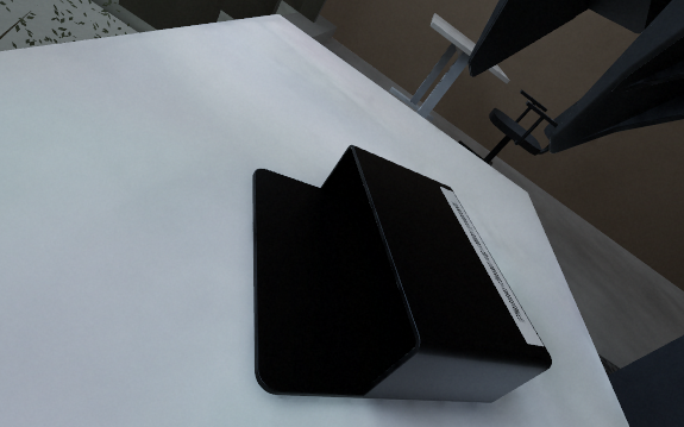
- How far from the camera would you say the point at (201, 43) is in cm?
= 29.5
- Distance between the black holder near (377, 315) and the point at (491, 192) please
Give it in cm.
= 29.8
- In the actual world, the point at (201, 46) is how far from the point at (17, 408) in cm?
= 26.2
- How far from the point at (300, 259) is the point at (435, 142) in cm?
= 31.6
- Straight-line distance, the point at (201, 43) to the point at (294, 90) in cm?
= 7.8
